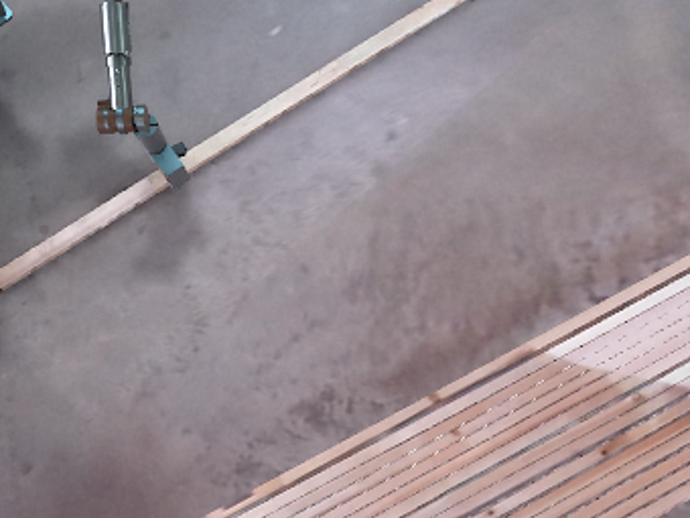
distance camera point [477, 389]
Use cm.
=> 192 cm
Distance of point [191, 90] from the lens (cm)?
=> 315 cm
What is the direct line distance between point [90, 269] and point [167, 21] (cm)?
=> 64 cm
